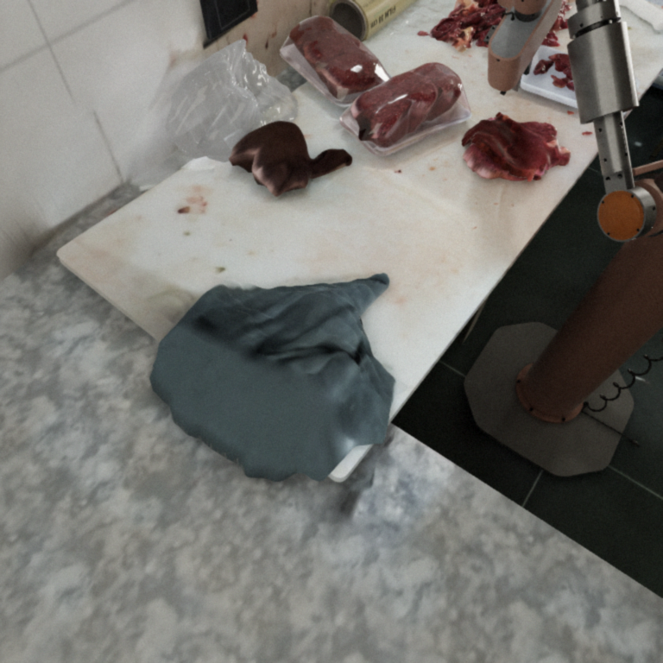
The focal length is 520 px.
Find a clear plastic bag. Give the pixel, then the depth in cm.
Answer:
[240,89], 79.0 cm

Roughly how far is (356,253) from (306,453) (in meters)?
0.312

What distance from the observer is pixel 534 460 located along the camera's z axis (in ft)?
5.014

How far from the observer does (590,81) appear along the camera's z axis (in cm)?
56.7

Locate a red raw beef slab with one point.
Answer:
[535,137]

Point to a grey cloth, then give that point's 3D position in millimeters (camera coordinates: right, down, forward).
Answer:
[311,355], at (-24, 29, 623)

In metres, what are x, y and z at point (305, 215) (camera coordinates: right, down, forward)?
(-0.040, -0.177, 0.792)

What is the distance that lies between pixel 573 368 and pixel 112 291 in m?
1.155

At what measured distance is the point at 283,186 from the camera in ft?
2.608

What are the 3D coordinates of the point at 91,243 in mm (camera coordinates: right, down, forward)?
(-341, -125, 738)

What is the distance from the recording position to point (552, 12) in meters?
0.711

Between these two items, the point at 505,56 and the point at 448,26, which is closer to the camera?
the point at 505,56

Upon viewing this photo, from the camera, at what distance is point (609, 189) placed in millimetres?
608

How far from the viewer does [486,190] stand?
83.9cm

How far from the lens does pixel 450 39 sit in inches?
41.26

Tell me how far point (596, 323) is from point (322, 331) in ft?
2.811

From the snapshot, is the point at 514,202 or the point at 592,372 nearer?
the point at 514,202

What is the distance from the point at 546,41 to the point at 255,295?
0.843 metres

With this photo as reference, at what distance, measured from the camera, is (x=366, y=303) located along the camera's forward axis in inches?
27.60
